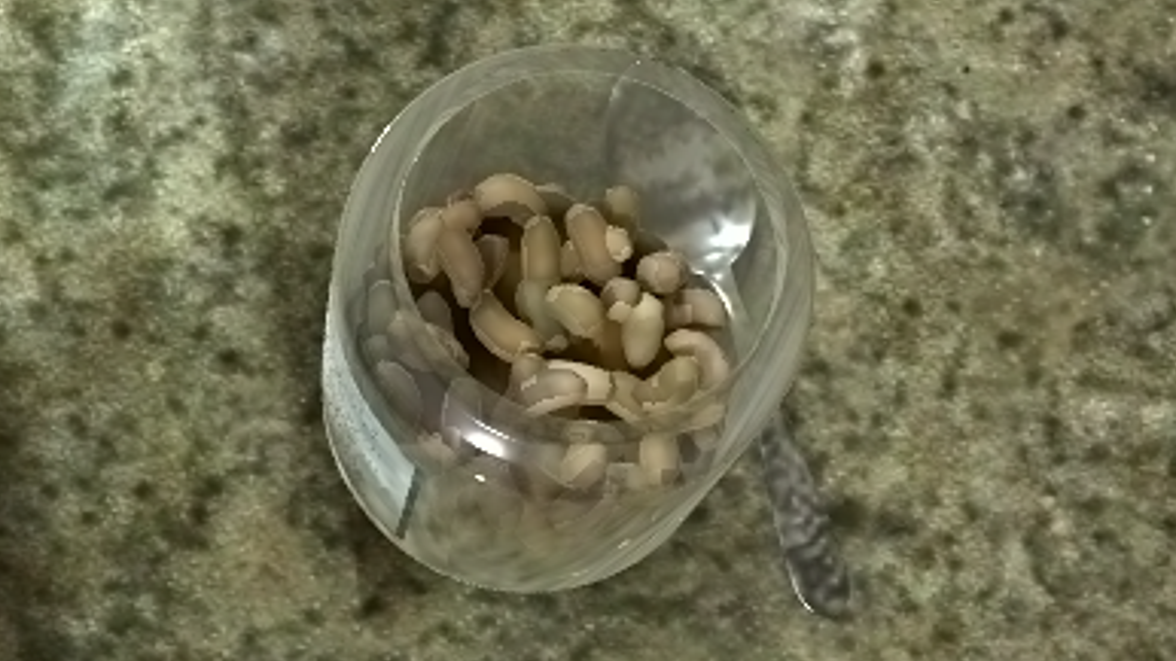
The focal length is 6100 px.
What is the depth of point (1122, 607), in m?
1.775
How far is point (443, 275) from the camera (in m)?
1.743
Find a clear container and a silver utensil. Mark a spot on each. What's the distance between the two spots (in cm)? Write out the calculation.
Clear container: pixel (589, 400), depth ~ 172.2 cm
Silver utensil: pixel (796, 507), depth ~ 177.2 cm
Gap in the image plane ~ 7.2 cm
Depth gap = 177.2 - 172.2 = 5.0 cm
Distance = sqrt(gap in the image plane**2 + depth gap**2) = sqrt(7.2**2 + 5.0**2) = 8.8 cm
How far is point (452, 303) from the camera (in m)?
1.740
